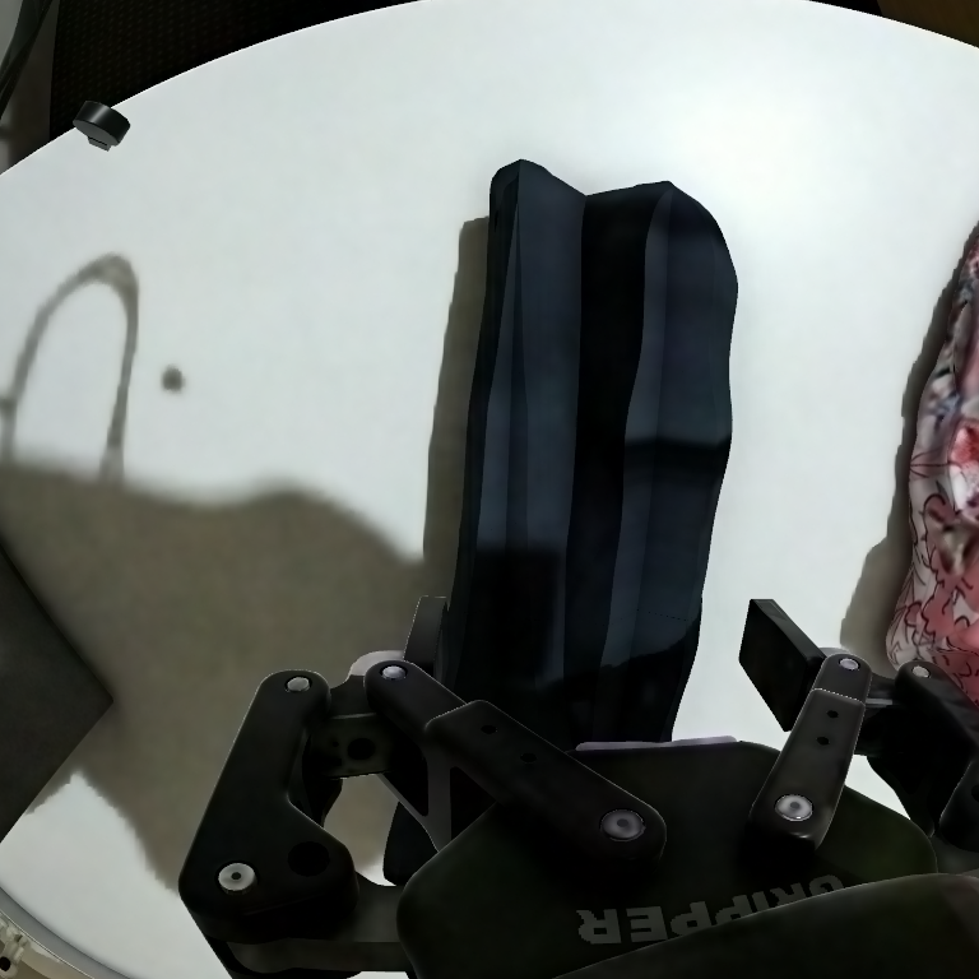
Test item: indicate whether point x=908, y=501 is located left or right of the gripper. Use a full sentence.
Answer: Compared with the jaws, point x=908, y=501 is off to the right.
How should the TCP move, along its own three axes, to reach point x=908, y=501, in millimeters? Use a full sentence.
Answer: Measured from the fingertips in the gripper frame, point x=908, y=501 lies 142 millimeters to the right, 26 millimeters up and 39 millimeters forward.
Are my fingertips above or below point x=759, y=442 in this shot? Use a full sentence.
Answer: The fingertips appear below point x=759, y=442 in the shot.
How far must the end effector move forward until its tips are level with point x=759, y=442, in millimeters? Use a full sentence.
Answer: Point x=759, y=442 lies ahead of the gripper tips, along the gripper axis, by 39 millimeters.
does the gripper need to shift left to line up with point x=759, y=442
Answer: nope
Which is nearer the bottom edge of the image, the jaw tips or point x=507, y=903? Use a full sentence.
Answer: Point x=507, y=903 is nearer the bottom of the image than the jaw tips.
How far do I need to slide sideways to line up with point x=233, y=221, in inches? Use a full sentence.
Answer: The off-center distance of point x=233, y=221 from the gripper centerline is 4.9 inches to the left.
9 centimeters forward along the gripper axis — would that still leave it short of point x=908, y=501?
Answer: nope
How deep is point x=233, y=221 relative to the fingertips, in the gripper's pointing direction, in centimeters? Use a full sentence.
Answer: The along-axis distance from the fingertips to point x=233, y=221 works out to 4.0 centimeters.
